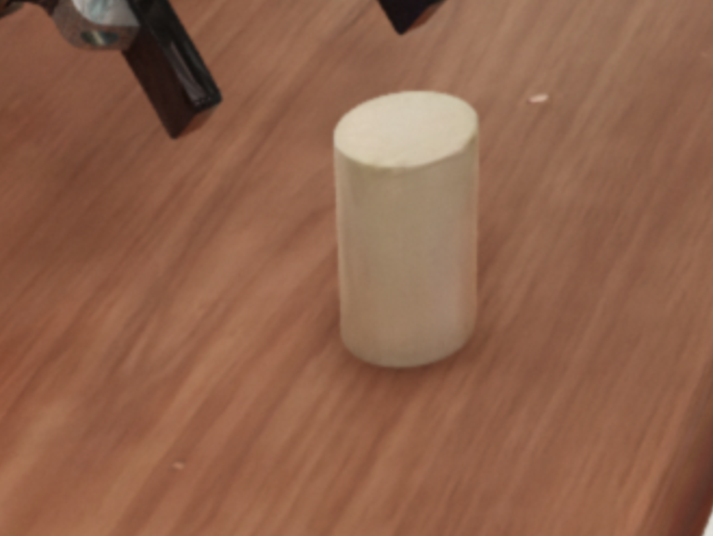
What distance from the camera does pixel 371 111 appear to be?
49.9 centimetres

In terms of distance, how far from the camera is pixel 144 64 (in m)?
0.51

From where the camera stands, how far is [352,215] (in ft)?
1.63

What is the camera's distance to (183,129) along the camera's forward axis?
504mm

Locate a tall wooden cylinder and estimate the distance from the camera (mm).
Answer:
(393, 270), 500 mm

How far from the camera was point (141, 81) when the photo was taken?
1.682ft

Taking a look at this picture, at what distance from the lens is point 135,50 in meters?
0.51

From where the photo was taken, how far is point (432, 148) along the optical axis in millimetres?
483
